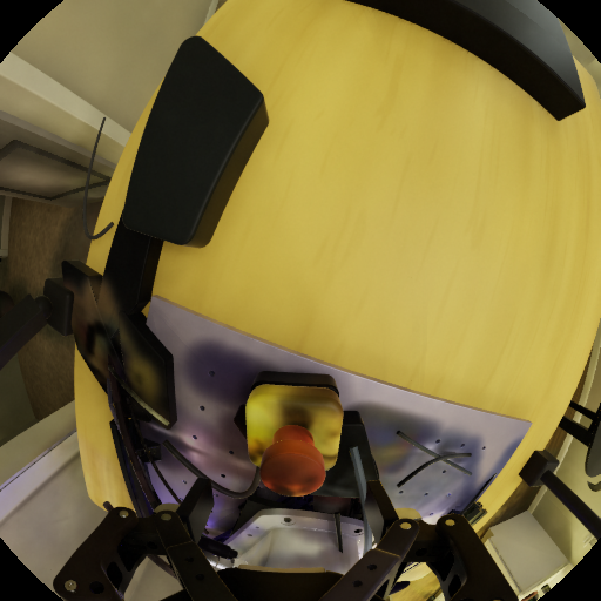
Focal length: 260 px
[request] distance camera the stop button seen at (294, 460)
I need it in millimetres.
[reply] 129 millimeters
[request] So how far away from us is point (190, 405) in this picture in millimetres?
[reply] 223 millimeters
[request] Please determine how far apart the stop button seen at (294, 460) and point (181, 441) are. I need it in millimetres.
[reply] 168 millimeters
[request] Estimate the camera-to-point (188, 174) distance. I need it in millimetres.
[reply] 167 millimeters
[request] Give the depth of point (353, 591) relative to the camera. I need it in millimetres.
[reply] 41 millimeters
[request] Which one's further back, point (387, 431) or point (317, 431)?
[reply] Point (387, 431)
